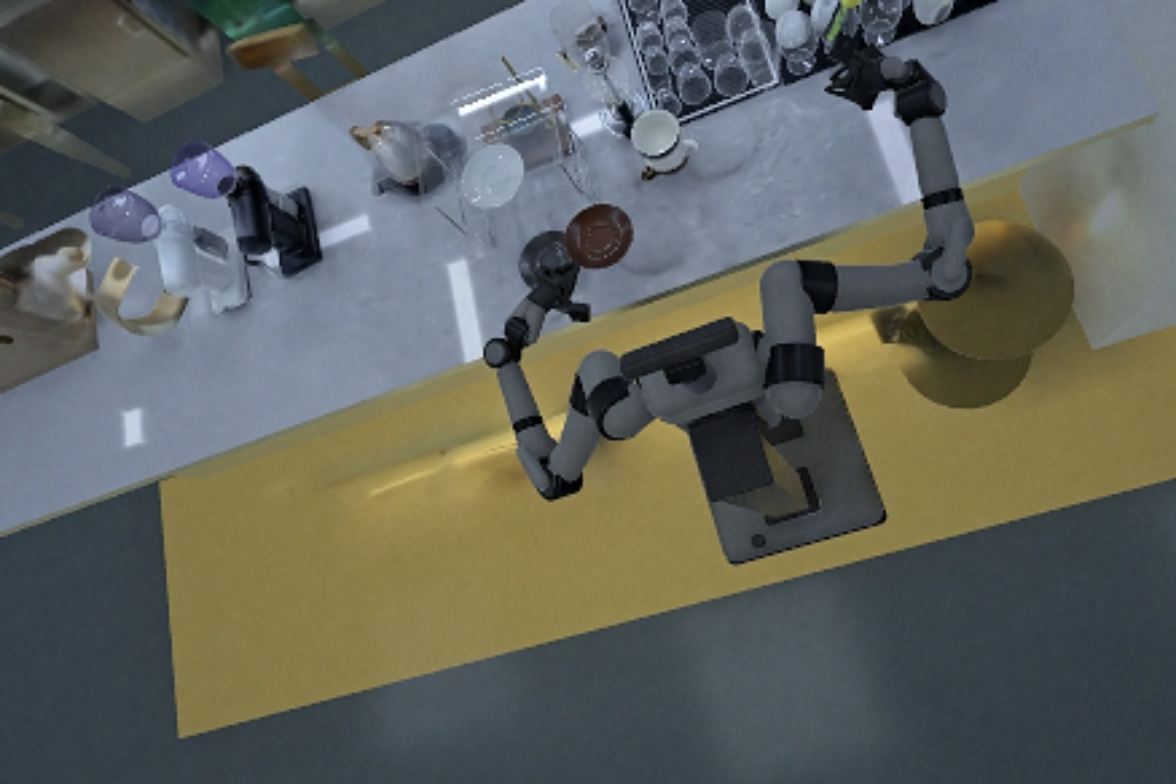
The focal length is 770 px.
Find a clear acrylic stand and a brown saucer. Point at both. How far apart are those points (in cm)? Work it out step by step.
Clear acrylic stand: pixel (500, 143), depth ≈ 160.8 cm
Brown saucer: pixel (592, 237), depth ≈ 168.5 cm
Difference across the image ≈ 26.3 cm
Depth difference = 168.5 - 160.8 = 7.7 cm
Total distance = √(difference across the image² + depth difference²) = √(26.3² + 7.7²) = 27.4 cm
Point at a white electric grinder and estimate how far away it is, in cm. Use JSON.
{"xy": [173, 240], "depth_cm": 191.8}
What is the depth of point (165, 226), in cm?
190.0
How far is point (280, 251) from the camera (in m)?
2.011
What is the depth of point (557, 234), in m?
1.812
